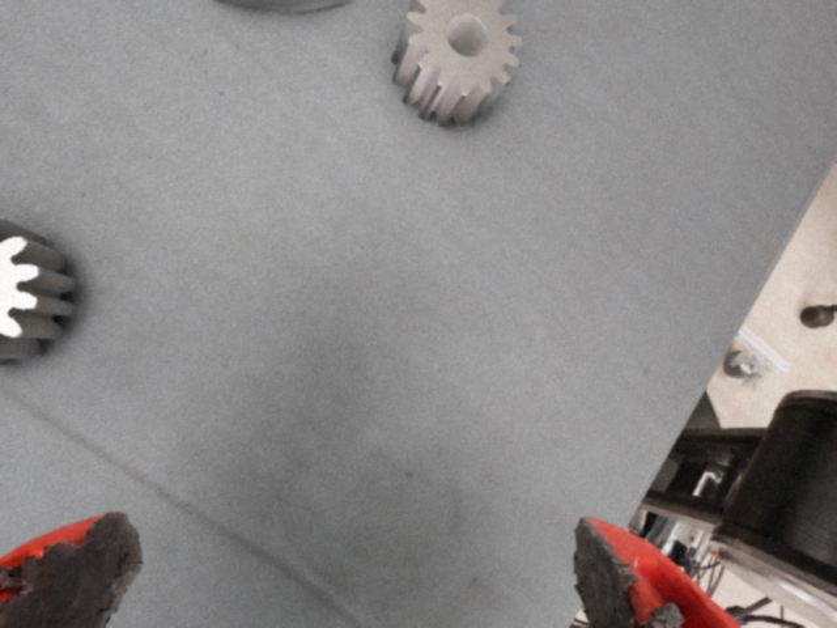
Q: depth of the silver planetary gear at 451,59
[A] 16.4 cm
[B] 9.4 cm
A: A
Q: What's the left-right and up-down distance between where the gripper is pointing and the silver planetary gear at 451,59?
[A] right: 2.0 cm; down: 10.0 cm
[B] right: 2.0 cm; up: 10.0 cm
A: B
Q: how far do I still have to push forward to be even with point 685,230
[A] 7.7 cm
[B] 3.8 cm
[C] 1.9 cm
[D] 15.6 cm
A: D
